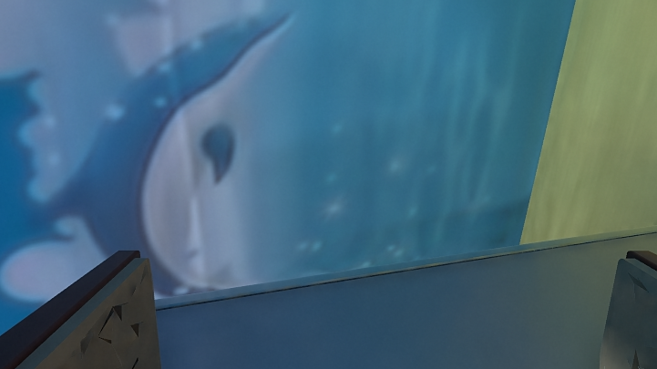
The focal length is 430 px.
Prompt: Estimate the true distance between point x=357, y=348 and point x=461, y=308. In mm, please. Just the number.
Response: 34

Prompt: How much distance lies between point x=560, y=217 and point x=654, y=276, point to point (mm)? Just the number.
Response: 256

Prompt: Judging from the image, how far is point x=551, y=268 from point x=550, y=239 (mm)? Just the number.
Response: 183

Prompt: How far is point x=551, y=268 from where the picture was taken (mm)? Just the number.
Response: 141

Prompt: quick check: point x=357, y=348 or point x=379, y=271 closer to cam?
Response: point x=357, y=348

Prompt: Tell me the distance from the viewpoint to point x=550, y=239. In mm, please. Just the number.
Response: 303

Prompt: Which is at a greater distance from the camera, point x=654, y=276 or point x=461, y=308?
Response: point x=461, y=308

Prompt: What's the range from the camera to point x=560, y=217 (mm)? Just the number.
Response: 293

